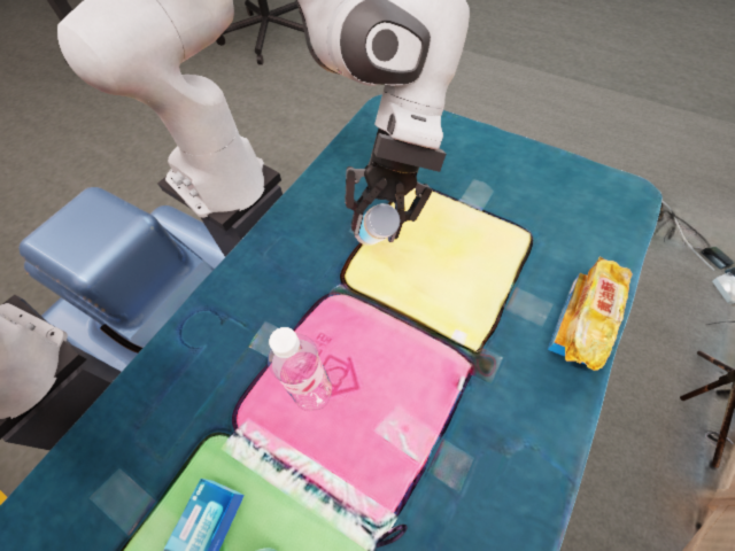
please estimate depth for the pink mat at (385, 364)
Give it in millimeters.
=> 655
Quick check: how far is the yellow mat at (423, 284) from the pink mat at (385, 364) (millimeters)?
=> 167
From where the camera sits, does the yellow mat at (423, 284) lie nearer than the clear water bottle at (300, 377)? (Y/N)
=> N.
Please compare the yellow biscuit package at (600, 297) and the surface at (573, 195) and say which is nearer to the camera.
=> yellow biscuit package at (600, 297)
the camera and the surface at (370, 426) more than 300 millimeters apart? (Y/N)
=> Y.
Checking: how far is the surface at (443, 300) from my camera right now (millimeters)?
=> 711
